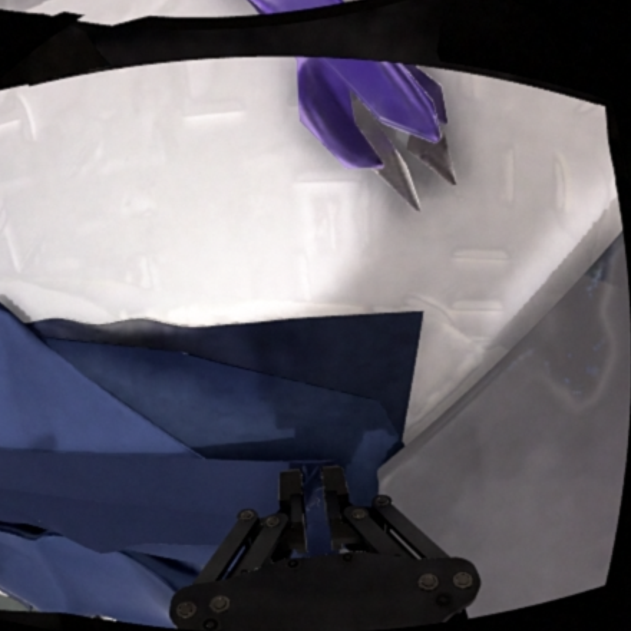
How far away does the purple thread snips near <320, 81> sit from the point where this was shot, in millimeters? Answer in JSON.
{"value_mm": 115}
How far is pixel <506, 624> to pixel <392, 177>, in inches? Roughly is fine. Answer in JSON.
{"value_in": 5}
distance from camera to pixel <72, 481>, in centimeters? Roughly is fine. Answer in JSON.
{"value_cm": 20}
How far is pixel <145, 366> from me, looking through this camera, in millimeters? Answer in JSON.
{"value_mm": 172}
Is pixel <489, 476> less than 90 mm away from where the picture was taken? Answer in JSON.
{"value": false}
